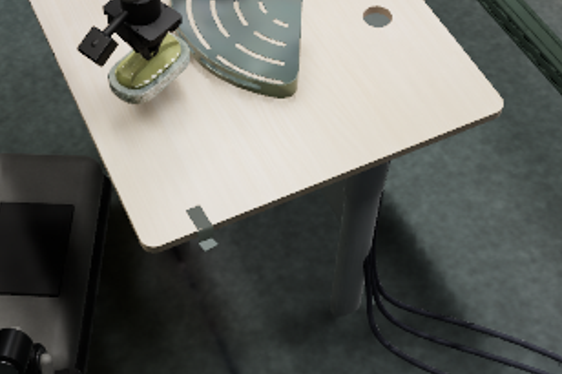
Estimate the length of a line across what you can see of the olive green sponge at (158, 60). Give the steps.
True span ~ 13.9 cm
Edge pixels: (115, 95), (184, 40)
Apparent span = sqrt((184 - 115)**2 + (95 - 40)**2) = 88 px
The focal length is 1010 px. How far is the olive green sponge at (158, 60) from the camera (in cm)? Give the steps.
Depth = focal length * true span / apparent span = 1010 * 13.9 / 88 = 159.5 cm
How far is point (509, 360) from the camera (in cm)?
194.3
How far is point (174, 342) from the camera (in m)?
2.017
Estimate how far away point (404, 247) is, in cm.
211.8
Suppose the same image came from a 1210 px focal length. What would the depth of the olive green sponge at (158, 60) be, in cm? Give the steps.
Depth = focal length * true span / apparent span = 1210 * 13.9 / 88 = 191.1 cm
